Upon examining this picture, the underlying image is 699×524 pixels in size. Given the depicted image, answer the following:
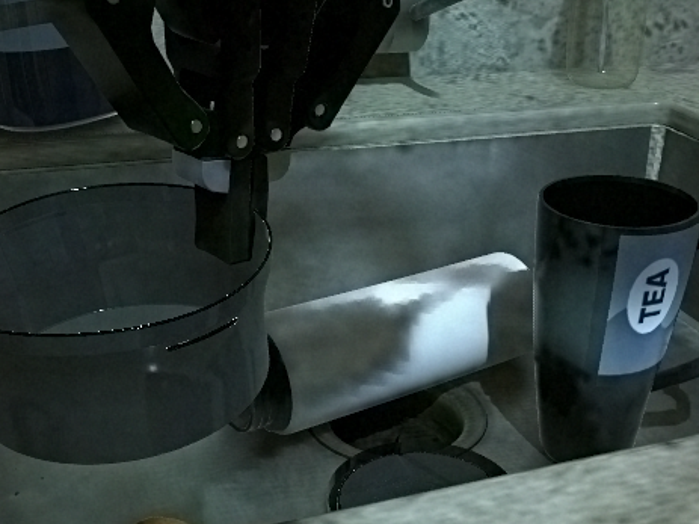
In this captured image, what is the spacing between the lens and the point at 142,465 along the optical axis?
577 mm

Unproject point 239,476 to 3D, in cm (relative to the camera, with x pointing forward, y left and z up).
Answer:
(57.1, 6.2, -12.2)

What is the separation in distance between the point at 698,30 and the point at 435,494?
0.700m

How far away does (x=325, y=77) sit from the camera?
340 millimetres

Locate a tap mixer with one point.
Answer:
(411, 30)

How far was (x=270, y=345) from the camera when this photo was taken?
576 mm

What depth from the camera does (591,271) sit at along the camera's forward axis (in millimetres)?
513

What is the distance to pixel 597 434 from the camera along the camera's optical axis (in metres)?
0.559

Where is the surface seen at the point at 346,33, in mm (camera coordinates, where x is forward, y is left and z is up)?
(344, 1, 78)

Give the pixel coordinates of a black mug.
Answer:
[622,233]

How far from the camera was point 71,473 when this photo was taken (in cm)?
56.7

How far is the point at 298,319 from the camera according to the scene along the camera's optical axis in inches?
23.27

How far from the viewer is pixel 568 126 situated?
2.427ft
